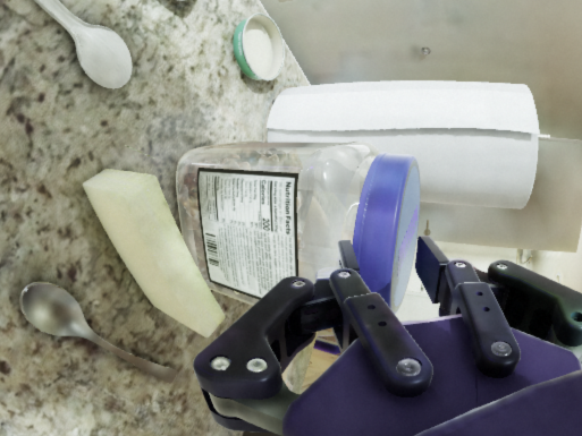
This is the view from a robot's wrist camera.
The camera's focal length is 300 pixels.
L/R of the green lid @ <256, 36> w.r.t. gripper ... left
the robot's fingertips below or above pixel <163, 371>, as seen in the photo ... above
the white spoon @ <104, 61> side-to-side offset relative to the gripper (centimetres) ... 17.0 left
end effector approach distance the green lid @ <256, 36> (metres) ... 0.172
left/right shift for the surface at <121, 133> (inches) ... 6.8 left
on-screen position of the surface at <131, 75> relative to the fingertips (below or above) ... above
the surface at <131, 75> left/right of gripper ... left
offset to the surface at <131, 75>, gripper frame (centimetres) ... 17.0 left / 11.1 up / 3.6 forward
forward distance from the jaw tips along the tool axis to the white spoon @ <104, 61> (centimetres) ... 0.5
